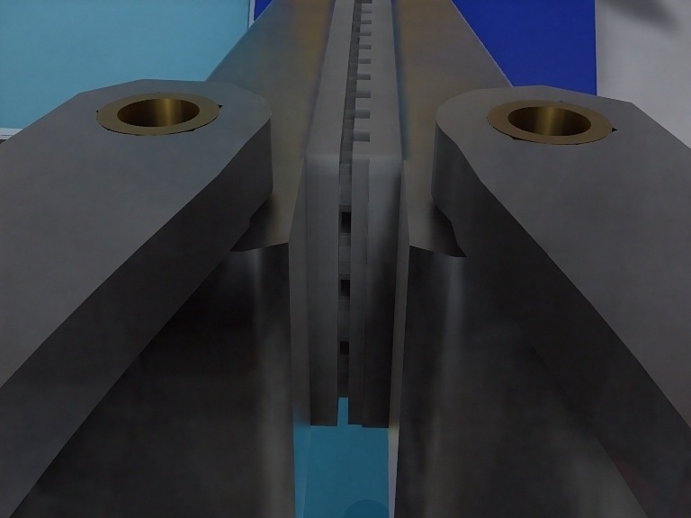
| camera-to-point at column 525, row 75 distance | 12 cm |
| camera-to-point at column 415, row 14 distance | 8 cm |
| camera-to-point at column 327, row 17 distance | 8 cm |
